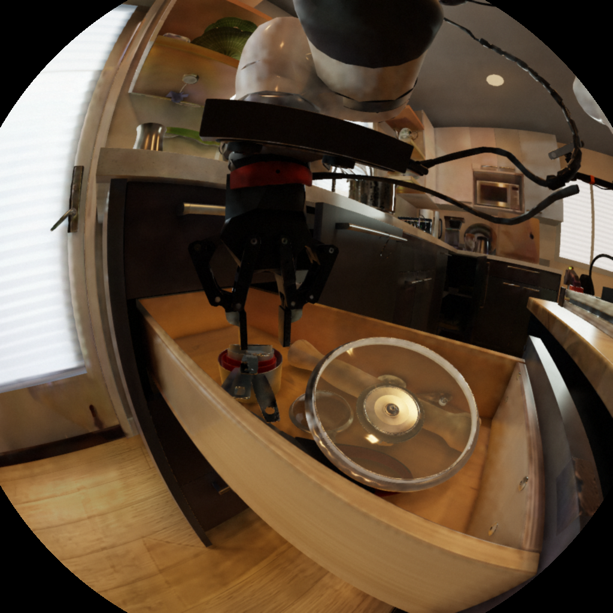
Query: Looking at this photo, what's the depth of the pale beige utensil at column 303, row 358, in cm?
Result: 35 cm
Query: Looking at this photo, what's the depth of the spot at pixel column 541, row 361, in cm?
Result: 15 cm
Query: Looking at this photo, what's the depth of the clear lid at column 390, row 423, in cm?
Result: 20 cm
Query: Looking at this photo, what's the depth of the measuring cup at column 263, row 349, in cm?
Result: 29 cm
Query: Looking at this photo, what's the depth of the spot at pixel column 361, row 49, in cm?
Result: 9 cm
Query: Looking at this photo, what's the depth of the spot at pixel column 336, row 522, in cm?
Result: 8 cm
Query: Tell me the distance from the viewpoint to the spot at pixel column 134, row 307. [cm]
Result: 28 cm
